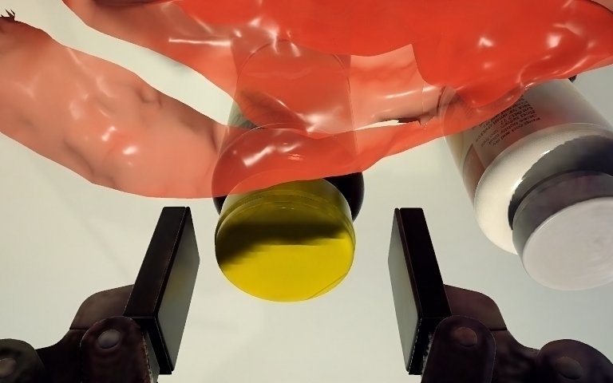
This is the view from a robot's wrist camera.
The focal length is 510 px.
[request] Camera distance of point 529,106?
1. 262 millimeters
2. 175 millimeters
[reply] 2.
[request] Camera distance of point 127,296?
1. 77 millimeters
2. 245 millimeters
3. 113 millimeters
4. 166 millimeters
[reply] 3.
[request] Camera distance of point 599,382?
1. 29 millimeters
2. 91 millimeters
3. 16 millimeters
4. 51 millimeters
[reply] 2.
